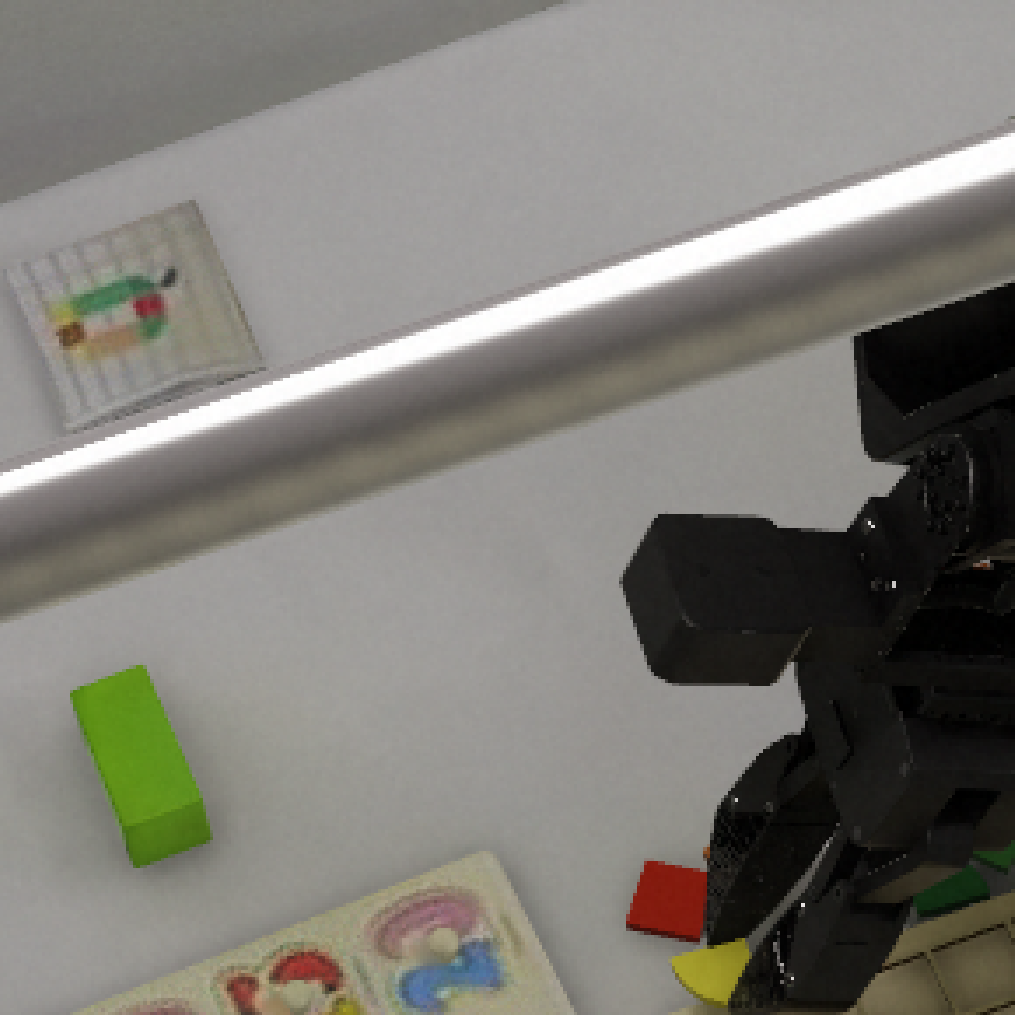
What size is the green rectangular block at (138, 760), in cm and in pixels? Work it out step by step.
Actual size ~ 6.9 cm
Endpoints: (105, 676), (176, 853)
Apparent size = sqrt((176 - 105)**2 + (853 - 676)**2) = 191 px
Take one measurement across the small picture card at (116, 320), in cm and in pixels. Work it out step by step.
Actual size ~ 7.7 cm
Endpoints: (35, 349), (230, 281)
Apparent size = sqrt((230 - 35)**2 + (349 - 281)**2) = 207 px
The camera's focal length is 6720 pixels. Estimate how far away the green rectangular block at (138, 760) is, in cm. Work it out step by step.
Distance = focal length * actual size / apparent size = 6720 * 6.9 / 191 = 242.8 cm
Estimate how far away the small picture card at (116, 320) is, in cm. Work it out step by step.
Distance = focal length * actual size / apparent size = 6720 * 7.7 / 207 = 250.0 cm
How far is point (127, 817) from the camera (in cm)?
235.4
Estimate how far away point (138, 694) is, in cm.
238.1
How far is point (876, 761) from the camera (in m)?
2.146
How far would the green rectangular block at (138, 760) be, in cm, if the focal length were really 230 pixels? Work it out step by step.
Distance = focal length * actual size / apparent size = 230 * 6.9 / 191 = 8.3 cm
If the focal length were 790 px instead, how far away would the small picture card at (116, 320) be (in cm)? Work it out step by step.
Distance = focal length * actual size / apparent size = 790 * 7.7 / 207 = 29.4 cm
